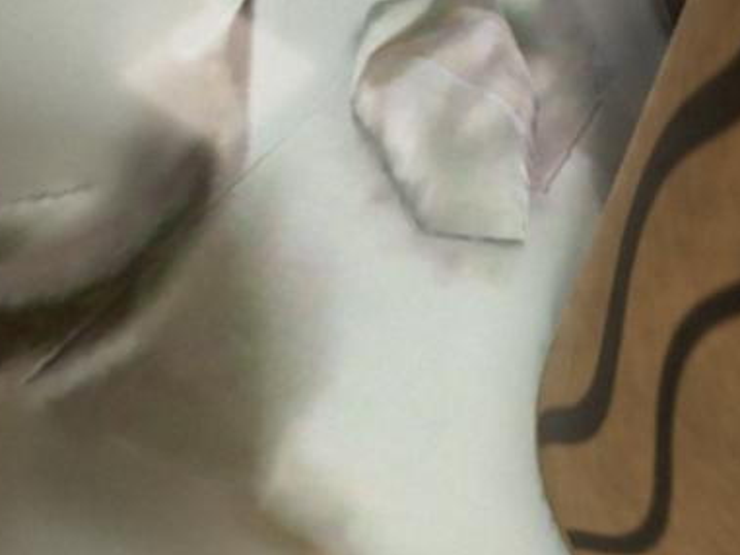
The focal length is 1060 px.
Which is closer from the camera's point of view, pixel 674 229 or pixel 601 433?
pixel 674 229

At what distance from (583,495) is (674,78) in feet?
0.175

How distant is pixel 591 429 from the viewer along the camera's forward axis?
0.112m

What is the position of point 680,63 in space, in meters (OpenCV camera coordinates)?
(0.024, -0.017, 0.082)

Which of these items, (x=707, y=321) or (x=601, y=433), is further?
(x=601, y=433)

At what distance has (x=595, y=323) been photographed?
0.107 metres

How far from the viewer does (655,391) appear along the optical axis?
94 millimetres

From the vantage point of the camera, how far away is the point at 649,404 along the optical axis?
96 millimetres

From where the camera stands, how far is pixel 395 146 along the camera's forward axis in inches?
6.08

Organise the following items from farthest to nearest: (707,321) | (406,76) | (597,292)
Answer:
(406,76), (597,292), (707,321)

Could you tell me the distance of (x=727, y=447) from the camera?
3.42 inches

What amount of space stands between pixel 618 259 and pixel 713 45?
1.11 inches

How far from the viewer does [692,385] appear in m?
0.088

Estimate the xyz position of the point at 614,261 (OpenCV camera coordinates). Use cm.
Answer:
(2.3, -0.2, 10.0)

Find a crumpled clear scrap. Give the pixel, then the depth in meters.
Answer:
(434, 130), 0.154 meters

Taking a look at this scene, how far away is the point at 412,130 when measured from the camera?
6.06 inches
